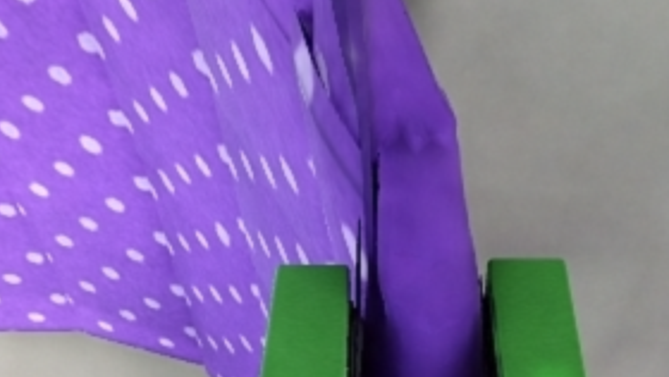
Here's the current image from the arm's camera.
The surface at 641,249: less than 30 cm from camera? (Y/N)
Answer: N
At what distance from the camera does the surface at 447,122 appear, in centimetres?
Answer: about 8.2 cm
Work out how far the surface at 333,79 is from the surface at 216,187. [centimetres]
Answer: about 18.5 cm
Which of the surface at 216,187 or the surface at 328,311 is the shorter distance from the camera?
Answer: the surface at 328,311
